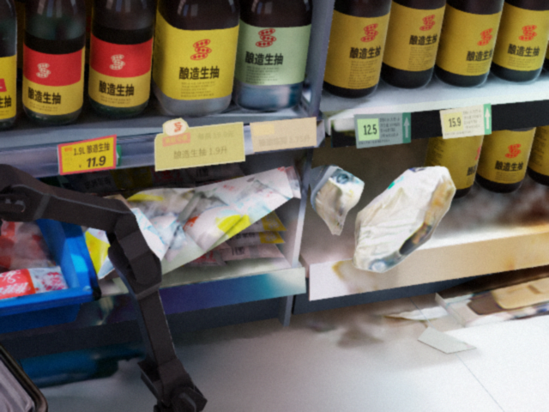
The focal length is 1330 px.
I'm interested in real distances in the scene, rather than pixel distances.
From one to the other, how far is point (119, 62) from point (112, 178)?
0.36 meters

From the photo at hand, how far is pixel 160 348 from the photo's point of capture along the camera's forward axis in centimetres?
205.3

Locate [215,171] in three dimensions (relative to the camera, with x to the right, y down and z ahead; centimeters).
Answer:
(-11.2, -6.6, 252.9)

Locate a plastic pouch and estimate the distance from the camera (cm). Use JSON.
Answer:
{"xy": [208, 232], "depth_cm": 229.0}

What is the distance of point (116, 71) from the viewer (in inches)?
85.06

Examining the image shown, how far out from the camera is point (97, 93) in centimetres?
219.4

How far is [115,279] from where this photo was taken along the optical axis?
231.3 centimetres

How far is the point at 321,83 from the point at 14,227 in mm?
583

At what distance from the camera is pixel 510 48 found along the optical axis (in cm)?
246.9

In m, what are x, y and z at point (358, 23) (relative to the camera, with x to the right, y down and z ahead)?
(0.143, -0.313, 2.285)

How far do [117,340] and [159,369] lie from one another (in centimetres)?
33.4

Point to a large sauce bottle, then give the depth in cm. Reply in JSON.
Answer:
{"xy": [123, 20], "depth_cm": 211.6}

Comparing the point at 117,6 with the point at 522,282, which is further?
the point at 522,282

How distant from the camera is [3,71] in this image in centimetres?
207.7

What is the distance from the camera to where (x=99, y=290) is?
2172 mm

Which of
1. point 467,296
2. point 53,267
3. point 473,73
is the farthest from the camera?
point 467,296

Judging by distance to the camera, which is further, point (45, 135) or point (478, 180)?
point (478, 180)

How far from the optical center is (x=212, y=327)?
8.085ft

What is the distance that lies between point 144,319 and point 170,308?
32.2 cm
